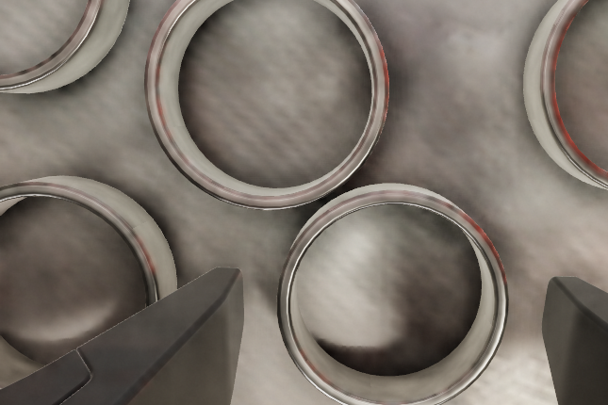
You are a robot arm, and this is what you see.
Prompt: Looking at the image, how far left or right of the fingertips is the loose metal ring at (x=111, y=4), in inches? No need to be exact. Answer in a sentence.
Response: That's 2 in to the left.

Prompt: Give the straight-line distance between the surface at (x=58, y=191) and the tool tip. Report lengths in inches. No need to be exact. Tell me briefly.
Response: 2 in, roughly.

Prompt: Which way to the surface at (x=560, y=36) from the tool tip, left or right? Answer in a sentence.
Response: I'd say right.

Prompt: From the wrist camera's point of view, how high or low is the loose metal ring at (x=111, y=4) relative to the gripper's aim, in inches? No need to be exact. Answer in a sentence.
Response: It's 2 in up.

Prompt: Is the surface at (x=545, y=88) sitting left or right of the fingertips? Tell me briefly.
Response: The surface at (x=545, y=88)? right.

